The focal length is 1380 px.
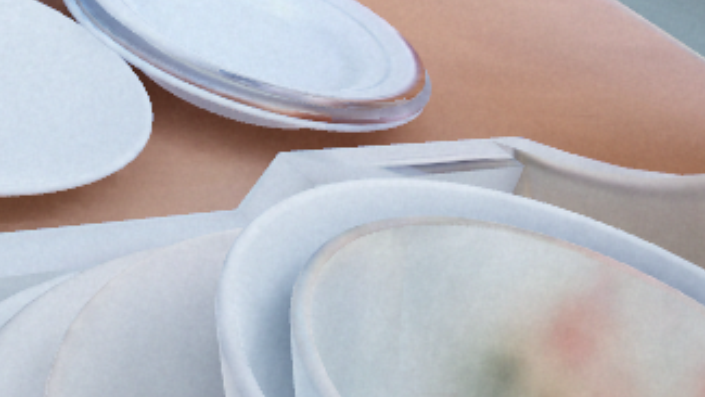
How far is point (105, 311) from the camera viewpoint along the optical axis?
263 mm

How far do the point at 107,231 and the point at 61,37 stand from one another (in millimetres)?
188

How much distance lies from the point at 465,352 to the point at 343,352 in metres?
0.04

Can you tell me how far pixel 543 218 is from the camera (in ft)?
1.01

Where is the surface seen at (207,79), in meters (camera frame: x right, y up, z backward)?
(-0.052, 0.043, -0.492)

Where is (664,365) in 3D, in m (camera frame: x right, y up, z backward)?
(0.066, -0.035, -0.297)

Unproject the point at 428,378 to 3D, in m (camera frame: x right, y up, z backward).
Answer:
(0.016, -0.038, -0.294)

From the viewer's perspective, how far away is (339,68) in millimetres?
572

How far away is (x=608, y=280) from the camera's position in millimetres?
300

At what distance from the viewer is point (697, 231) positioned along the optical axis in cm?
37.1

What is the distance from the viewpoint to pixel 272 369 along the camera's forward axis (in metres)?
0.27

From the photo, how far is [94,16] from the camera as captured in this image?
19.87 inches

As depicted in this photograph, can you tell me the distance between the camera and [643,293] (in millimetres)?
299

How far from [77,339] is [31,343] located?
2.3 cm

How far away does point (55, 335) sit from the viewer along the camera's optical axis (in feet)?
0.90

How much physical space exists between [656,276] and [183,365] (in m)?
0.11
